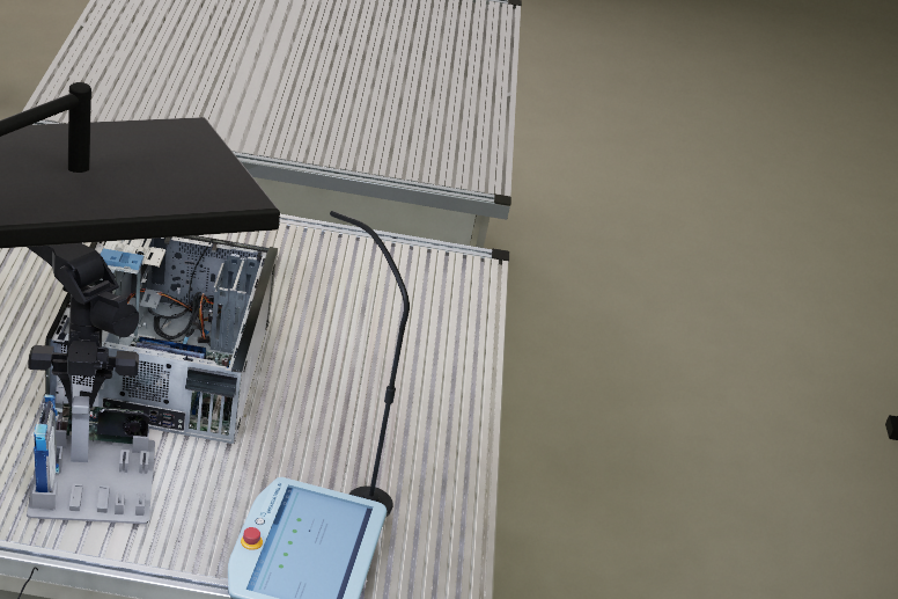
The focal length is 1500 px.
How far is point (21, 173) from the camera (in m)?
1.930
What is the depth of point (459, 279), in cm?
330.3
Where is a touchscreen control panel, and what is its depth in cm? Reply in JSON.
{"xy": [309, 572], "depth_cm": 251.2}
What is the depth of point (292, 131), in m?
3.742
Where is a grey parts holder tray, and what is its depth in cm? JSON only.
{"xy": [107, 481], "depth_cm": 266.3}
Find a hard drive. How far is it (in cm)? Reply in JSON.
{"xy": [45, 483], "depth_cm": 256.9}
